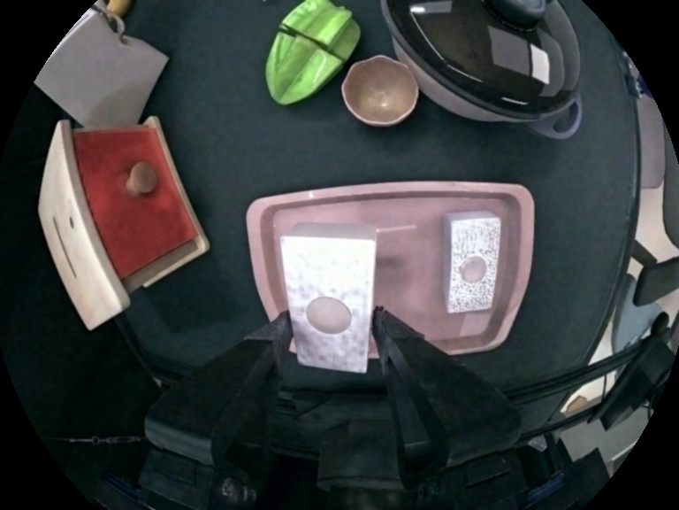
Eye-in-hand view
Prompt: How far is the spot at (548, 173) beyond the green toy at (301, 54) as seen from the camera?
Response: 28 mm.

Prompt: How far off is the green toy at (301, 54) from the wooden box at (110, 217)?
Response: 160 mm.

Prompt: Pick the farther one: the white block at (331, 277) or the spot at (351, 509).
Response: The spot at (351, 509).

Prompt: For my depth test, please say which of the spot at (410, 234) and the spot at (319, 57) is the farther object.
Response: The spot at (410, 234).

